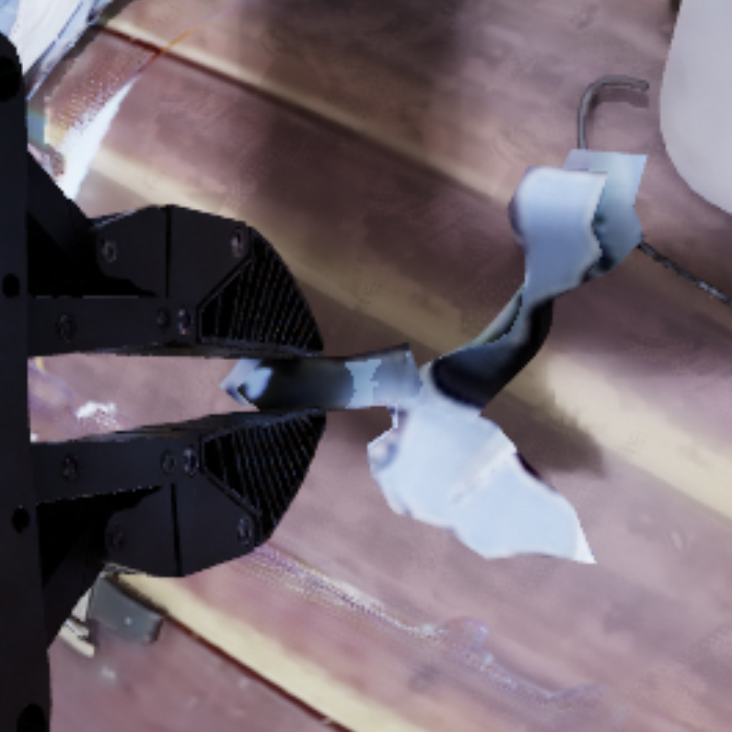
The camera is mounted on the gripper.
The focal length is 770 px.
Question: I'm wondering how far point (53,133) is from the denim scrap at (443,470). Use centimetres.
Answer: approx. 28.3 cm

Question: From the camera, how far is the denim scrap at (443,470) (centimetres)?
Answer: approx. 17.9 cm

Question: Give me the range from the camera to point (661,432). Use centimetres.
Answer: approx. 26.2 cm

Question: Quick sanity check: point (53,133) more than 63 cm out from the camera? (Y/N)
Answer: N

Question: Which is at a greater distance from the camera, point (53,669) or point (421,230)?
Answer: point (53,669)

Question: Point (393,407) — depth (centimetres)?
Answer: approx. 18.5 cm

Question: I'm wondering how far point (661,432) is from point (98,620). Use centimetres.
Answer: approx. 26.3 cm

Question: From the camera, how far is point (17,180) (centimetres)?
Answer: approx. 7.9 cm

